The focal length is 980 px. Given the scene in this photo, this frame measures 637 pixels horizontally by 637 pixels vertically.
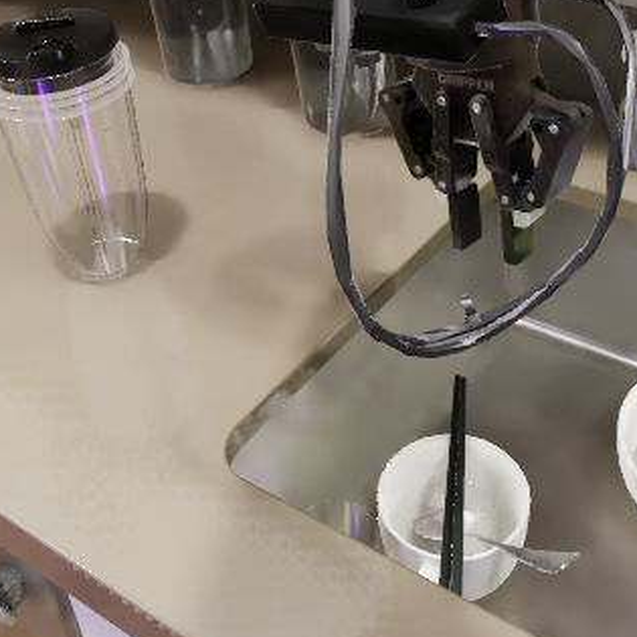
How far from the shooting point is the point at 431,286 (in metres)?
0.832

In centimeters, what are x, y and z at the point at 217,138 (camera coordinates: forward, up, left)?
(95.7, 17.7, 9.8)

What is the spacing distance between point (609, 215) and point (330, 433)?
397mm

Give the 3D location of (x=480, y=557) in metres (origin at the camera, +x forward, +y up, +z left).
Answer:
(0.692, -0.157, -0.111)

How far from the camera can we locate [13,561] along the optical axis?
72.9 cm

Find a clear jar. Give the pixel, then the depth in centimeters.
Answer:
[83,197], 72.6 centimeters

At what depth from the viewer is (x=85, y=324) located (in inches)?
29.80

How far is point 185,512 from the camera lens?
61.1cm

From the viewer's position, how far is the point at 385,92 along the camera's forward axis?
0.570 metres

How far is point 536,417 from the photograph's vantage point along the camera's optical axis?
0.883 metres

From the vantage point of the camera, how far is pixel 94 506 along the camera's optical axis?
624mm

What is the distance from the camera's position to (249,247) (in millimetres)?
809
